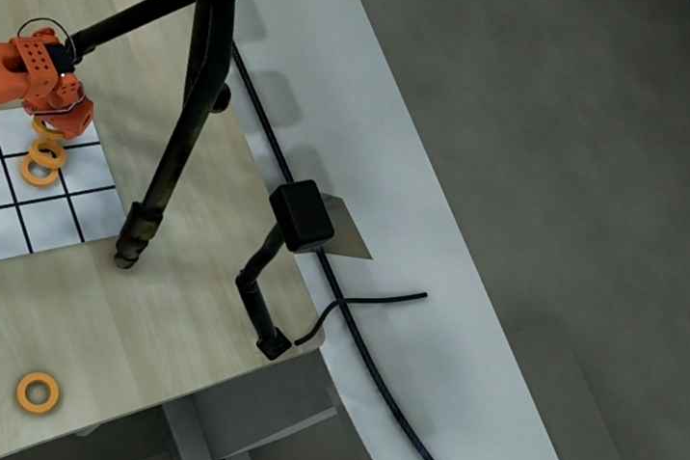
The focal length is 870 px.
Q1. Measure the width of the orange circle @ (54, 390) from the image. Answer in cm. Reply in plain English.
A1. In reality, the orange circle @ (54, 390) is 4.3 cm wide.

